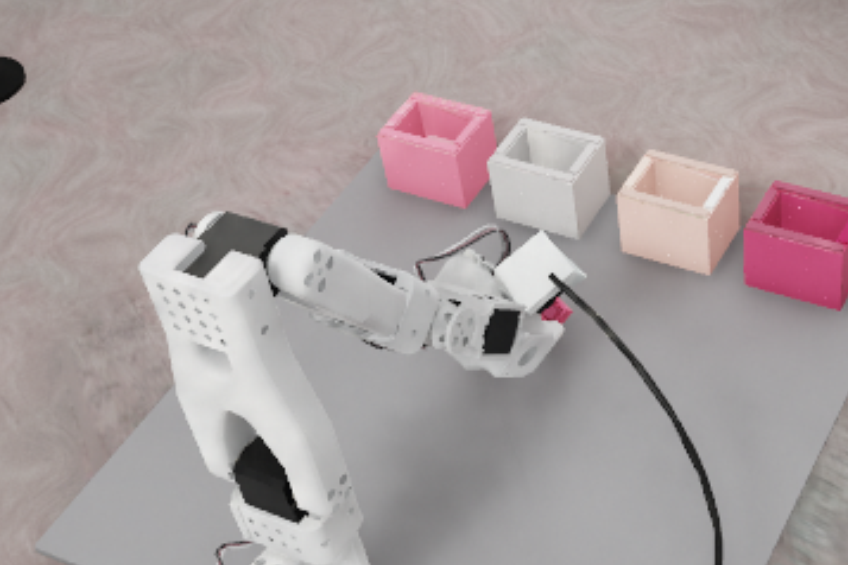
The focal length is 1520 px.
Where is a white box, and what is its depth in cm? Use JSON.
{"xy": [571, 174], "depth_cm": 96.2}
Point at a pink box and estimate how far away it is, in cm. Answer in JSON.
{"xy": [412, 143], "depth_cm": 100.4}
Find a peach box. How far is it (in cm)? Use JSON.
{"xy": [654, 212], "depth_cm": 94.2}
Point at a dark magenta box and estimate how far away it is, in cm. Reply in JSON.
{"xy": [787, 238], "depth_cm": 90.6}
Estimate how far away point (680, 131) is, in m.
1.069
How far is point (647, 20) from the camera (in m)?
1.167
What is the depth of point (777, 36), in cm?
113.8
